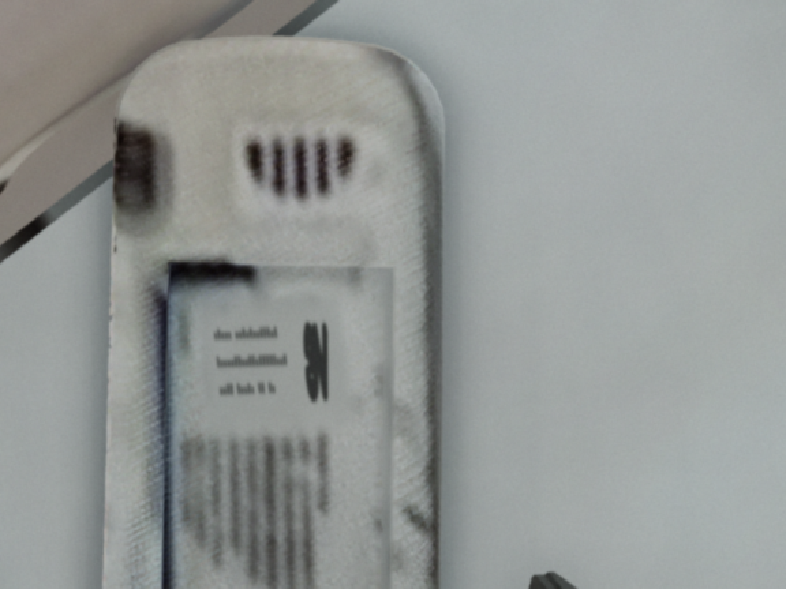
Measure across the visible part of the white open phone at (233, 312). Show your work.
True size ≈ 5.1 cm
Opposite edges: (109, 311), (443, 315)
Size in pixels = √((443 - 109)² + (315 - 311)²) = 334 px
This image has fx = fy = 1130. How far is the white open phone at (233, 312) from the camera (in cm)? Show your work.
Distance = focal length · true size / size in pixels = 1130 · 5.1 / 334 = 17.3 cm
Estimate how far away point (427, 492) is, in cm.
17.0
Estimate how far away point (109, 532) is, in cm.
16.9
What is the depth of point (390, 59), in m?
0.173
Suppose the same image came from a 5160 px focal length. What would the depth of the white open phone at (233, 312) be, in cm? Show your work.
Distance = focal length · true size / size in pixels = 5160 · 5.1 / 334 = 78.8 cm
